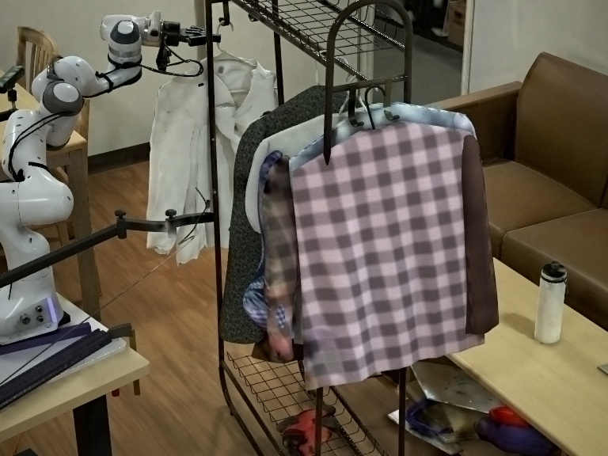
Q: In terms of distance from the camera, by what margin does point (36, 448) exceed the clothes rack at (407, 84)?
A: about 102 cm
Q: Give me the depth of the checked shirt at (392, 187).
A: about 274 cm
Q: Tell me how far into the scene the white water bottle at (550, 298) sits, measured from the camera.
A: about 334 cm
